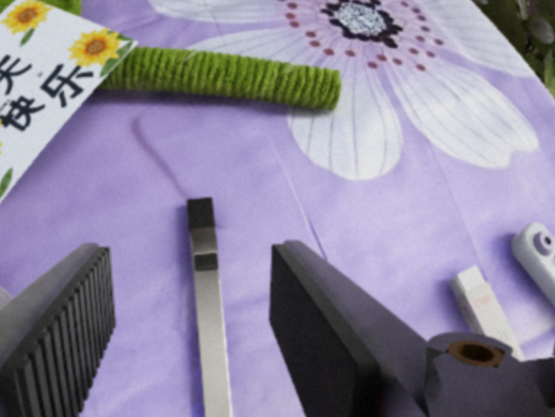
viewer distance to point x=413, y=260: 214 mm
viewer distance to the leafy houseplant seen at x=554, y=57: 400 mm
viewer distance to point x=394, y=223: 222 mm
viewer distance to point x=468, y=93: 274 mm
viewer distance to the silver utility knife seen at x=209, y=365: 176 mm
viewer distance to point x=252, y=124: 243 mm
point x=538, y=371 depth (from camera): 48 mm
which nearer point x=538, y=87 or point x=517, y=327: point x=517, y=327
